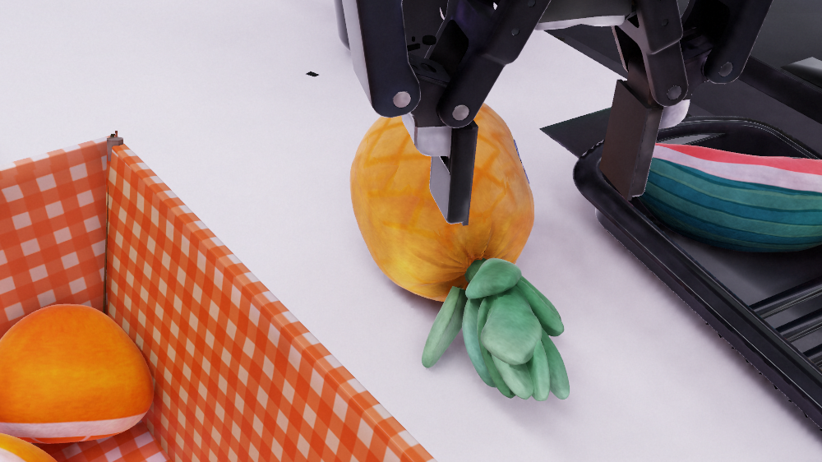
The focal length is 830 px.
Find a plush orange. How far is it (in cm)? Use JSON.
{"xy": [39, 374], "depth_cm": 26.0}
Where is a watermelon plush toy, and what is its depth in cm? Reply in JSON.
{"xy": [723, 191], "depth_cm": 40.9}
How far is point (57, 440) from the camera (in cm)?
26.5
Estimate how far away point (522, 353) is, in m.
0.296
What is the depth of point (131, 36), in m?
0.577
